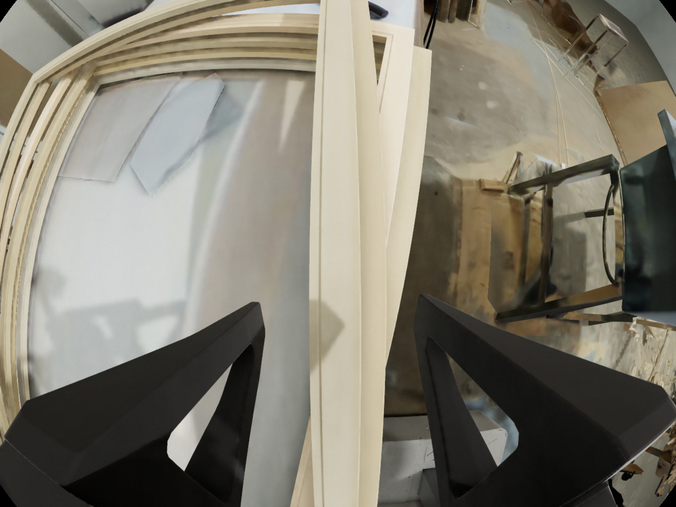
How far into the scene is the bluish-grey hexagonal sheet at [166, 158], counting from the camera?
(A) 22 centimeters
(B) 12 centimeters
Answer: A
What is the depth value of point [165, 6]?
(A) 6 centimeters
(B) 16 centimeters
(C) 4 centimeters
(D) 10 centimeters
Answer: B
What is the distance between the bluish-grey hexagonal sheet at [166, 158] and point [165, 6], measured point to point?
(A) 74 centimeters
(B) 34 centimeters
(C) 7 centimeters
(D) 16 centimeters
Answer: D
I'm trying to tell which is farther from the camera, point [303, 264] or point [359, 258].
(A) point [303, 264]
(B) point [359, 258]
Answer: A
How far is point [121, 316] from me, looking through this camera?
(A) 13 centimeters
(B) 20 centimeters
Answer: B
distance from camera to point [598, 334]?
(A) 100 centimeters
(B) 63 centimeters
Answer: A
